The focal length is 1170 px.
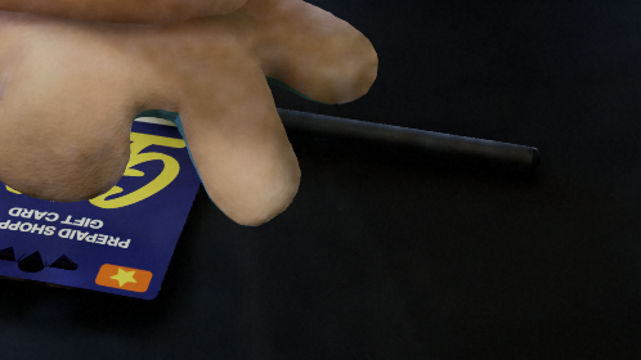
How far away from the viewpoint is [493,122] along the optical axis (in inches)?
19.32

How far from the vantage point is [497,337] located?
1.300 feet

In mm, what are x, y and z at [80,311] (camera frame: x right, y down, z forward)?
(-81, 45, 394)

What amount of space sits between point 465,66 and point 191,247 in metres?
0.167

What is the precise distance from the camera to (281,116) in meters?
0.469

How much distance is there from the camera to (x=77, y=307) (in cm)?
39.6

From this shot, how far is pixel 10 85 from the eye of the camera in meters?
0.294

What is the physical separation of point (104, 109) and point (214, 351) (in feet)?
0.374

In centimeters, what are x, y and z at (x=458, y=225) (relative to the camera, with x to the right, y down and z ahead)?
(5.0, 1.7, 43.9)

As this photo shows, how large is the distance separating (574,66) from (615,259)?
0.125 meters

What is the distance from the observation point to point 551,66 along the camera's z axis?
0.526m

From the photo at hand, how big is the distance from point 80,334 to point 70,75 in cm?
12.0

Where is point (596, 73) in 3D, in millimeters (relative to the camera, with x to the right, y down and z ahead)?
(119, -47, 523)

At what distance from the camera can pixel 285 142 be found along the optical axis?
320mm

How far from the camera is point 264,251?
423mm

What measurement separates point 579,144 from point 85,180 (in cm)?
24.0

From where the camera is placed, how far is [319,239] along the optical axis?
1.407 ft
